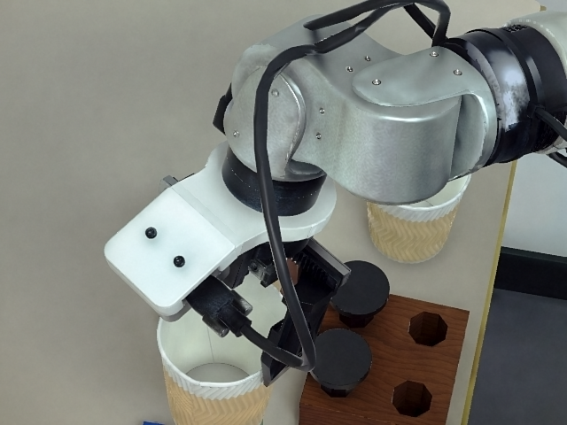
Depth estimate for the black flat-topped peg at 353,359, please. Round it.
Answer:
4 ft.
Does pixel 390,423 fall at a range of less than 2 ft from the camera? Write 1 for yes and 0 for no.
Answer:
0
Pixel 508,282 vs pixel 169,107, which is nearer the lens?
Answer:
Pixel 169,107.
